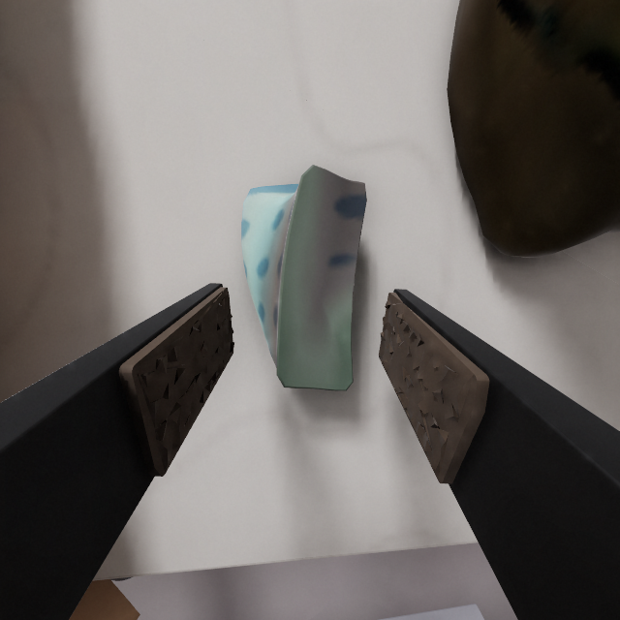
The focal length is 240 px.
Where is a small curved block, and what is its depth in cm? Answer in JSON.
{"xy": [297, 296], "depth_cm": 8.9}
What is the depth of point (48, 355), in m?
0.123
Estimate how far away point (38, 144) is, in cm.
11.4
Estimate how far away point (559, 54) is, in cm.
7.1
